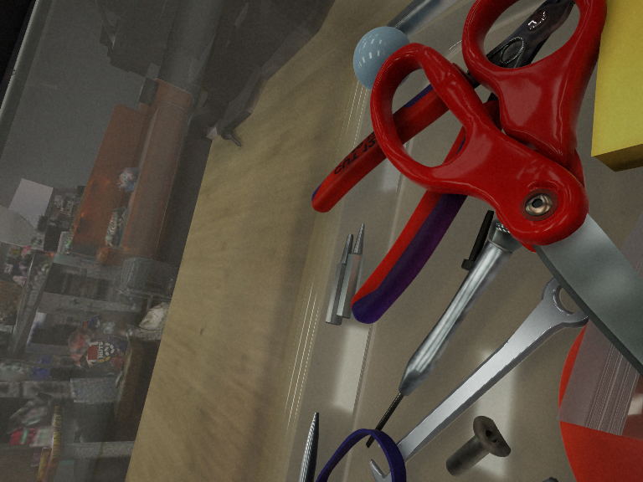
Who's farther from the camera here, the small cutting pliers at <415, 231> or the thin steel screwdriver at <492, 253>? the small cutting pliers
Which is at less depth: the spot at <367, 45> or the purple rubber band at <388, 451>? the purple rubber band at <388, 451>
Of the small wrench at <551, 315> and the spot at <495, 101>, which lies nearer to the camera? the small wrench at <551, 315>
